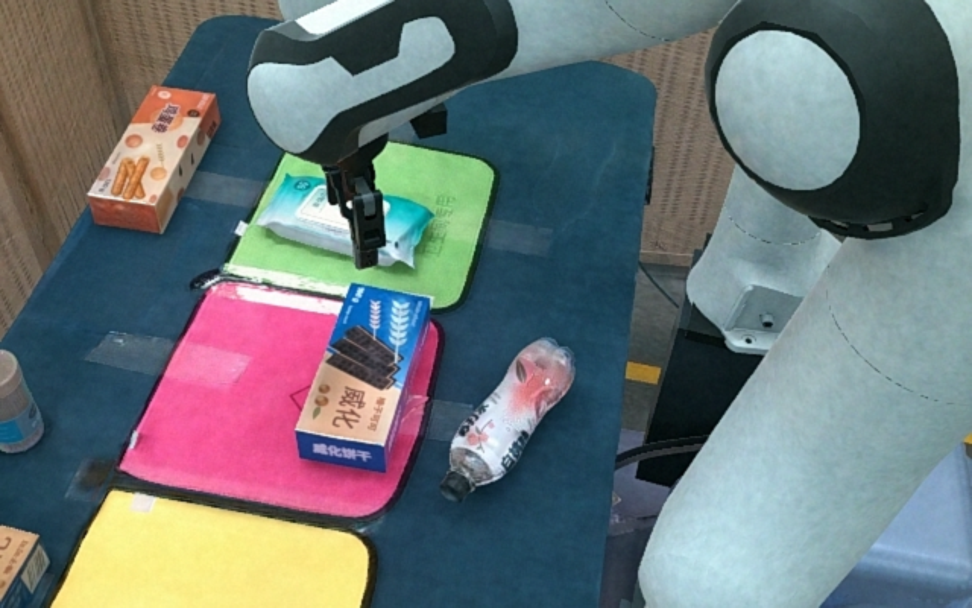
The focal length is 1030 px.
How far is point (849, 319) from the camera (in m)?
0.501
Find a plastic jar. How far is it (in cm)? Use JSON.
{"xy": [26, 427], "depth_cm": 104.6}
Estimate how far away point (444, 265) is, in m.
1.269
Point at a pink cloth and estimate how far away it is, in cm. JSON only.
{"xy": [233, 395], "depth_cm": 112.2}
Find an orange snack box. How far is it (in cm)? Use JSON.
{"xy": [143, 195], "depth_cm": 125.7}
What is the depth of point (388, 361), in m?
1.095
